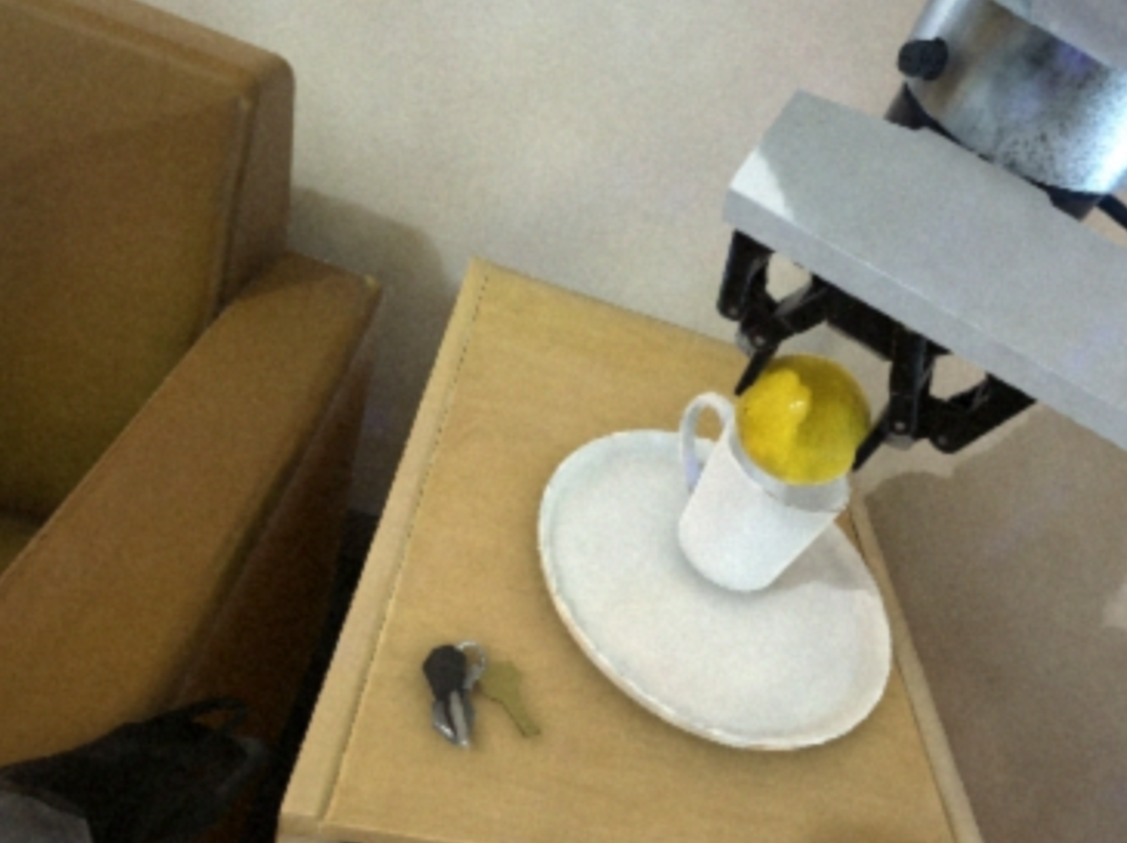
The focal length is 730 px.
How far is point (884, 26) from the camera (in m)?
0.771
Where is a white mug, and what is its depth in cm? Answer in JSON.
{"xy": [745, 545], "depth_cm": 47.3}
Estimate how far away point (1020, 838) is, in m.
0.526
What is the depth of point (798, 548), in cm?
47.8
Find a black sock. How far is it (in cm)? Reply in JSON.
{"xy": [162, 773], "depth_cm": 35.9}
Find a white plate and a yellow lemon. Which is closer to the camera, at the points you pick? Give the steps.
White plate: at (619, 606), depth ~ 47.2 cm
Yellow lemon: at (816, 440), depth ~ 34.6 cm
Comparison: 34.6 < 47.2
Closer to the camera: yellow lemon
